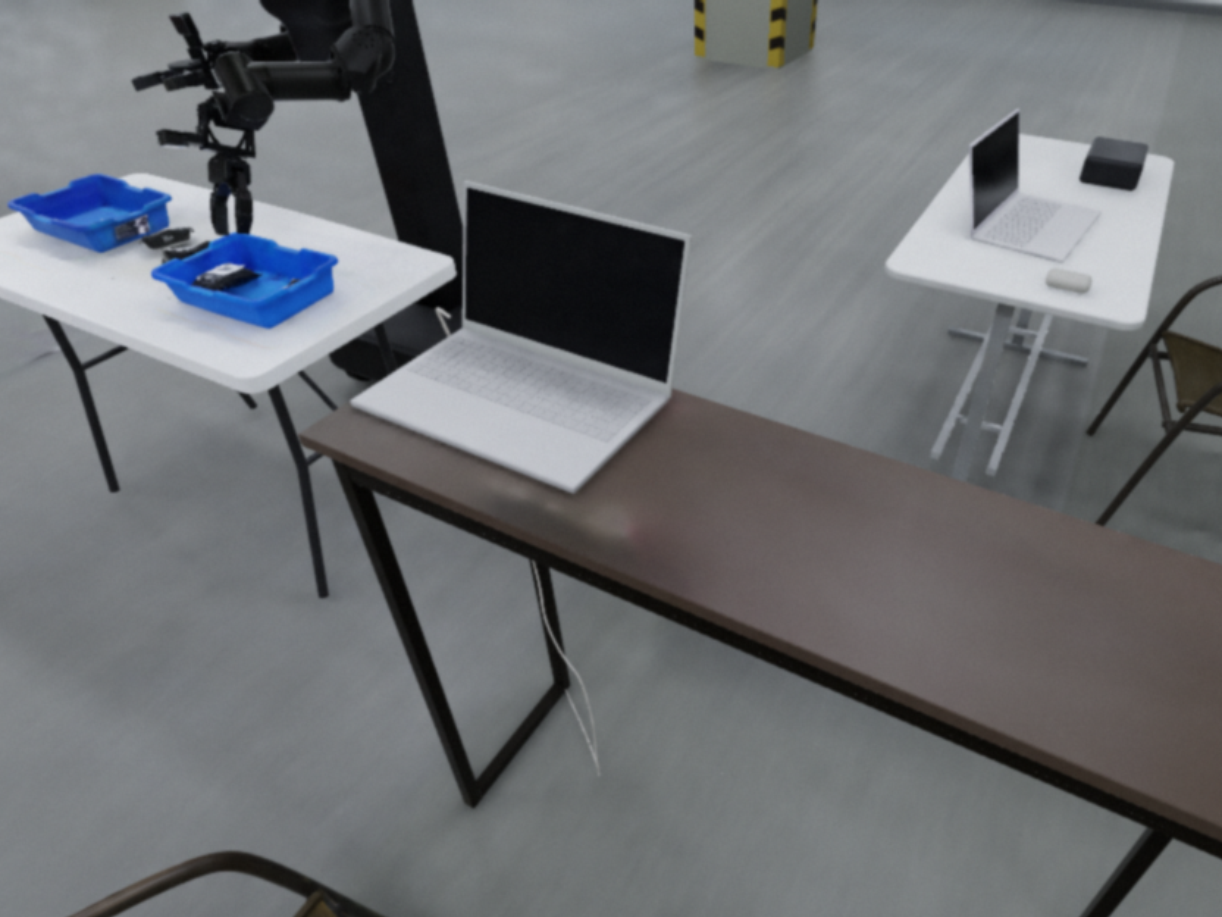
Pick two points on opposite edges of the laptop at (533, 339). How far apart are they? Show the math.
True size ≈ 36.6 cm
Edges: (487, 459), (585, 210)
Size in pixels = √((585 - 487)² + (459 - 210)²) = 268 px
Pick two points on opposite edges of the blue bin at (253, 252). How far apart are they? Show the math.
True size ≈ 33.3 cm
Edges: (171, 259), (324, 297)
Size in pixels = √((324 - 171)² + (297 - 259)²) = 158 px
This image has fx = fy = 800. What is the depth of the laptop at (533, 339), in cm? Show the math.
Distance = focal length · true size / size in pixels = 800 · 36.6 / 268 = 109.3 cm
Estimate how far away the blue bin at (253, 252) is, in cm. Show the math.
Distance = focal length · true size / size in pixels = 800 · 33.3 / 158 = 168.6 cm
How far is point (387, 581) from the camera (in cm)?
122.3
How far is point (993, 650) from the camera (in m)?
0.815
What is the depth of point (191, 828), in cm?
163.7
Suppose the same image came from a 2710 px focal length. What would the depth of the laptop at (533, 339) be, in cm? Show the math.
Distance = focal length · true size / size in pixels = 2710 · 36.6 / 268 = 370.1 cm
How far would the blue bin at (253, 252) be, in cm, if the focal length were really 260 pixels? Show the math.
Distance = focal length · true size / size in pixels = 260 · 33.3 / 158 = 54.8 cm
